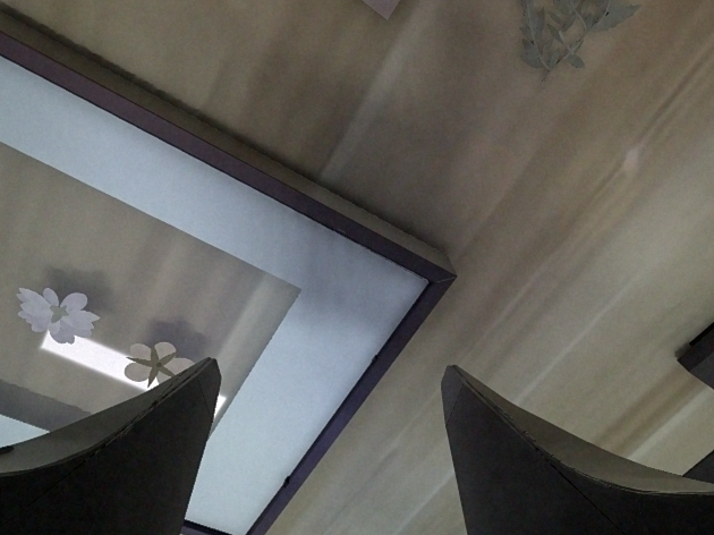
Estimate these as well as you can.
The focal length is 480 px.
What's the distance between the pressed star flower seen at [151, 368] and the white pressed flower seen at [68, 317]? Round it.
They're about 2 inches apart.
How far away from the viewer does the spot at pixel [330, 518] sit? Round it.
Depth: 13 inches.
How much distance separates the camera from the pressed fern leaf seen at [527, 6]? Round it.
8 inches, roughly.
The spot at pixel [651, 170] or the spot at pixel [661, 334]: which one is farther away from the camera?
That's the spot at pixel [661, 334].
